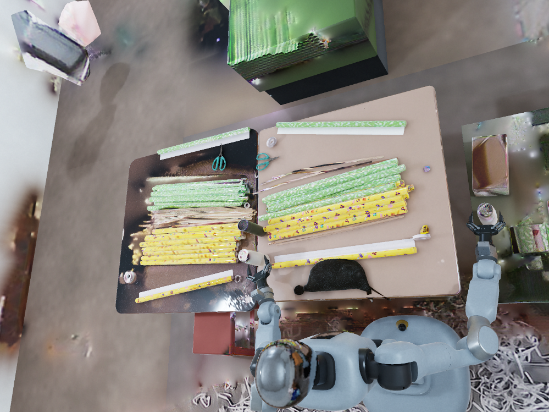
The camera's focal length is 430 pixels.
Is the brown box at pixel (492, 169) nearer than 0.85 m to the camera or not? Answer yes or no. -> no
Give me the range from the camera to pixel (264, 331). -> 1.85 m, roughly.
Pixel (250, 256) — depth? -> 2.04 m from the camera.
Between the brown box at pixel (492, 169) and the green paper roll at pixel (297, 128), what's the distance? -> About 0.96 m.
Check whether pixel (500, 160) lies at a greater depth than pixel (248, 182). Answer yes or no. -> no
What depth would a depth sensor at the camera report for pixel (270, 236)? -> Its depth is about 2.18 m.
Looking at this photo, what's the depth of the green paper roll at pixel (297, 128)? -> I'd estimate 2.29 m.
